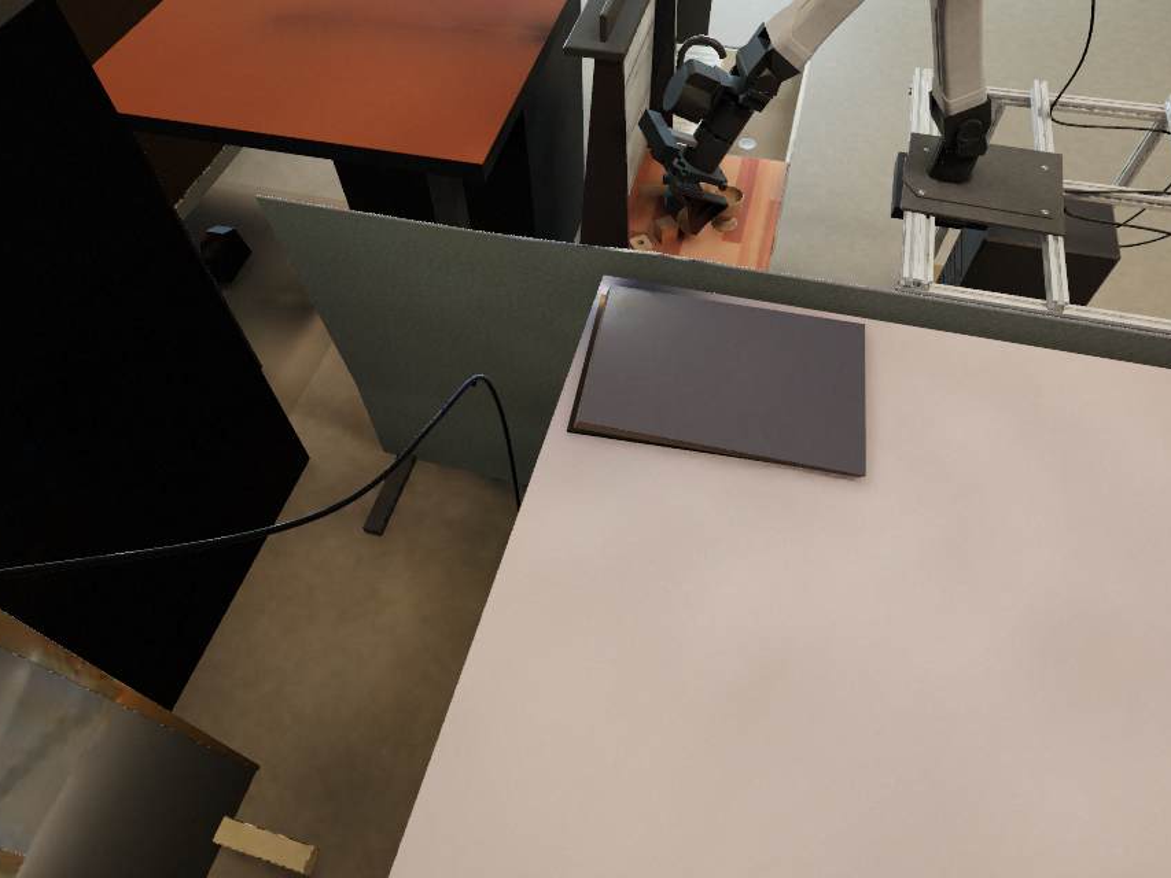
Prompt: Whats the length of the laptop
In m, please.
Response: 0.310 m

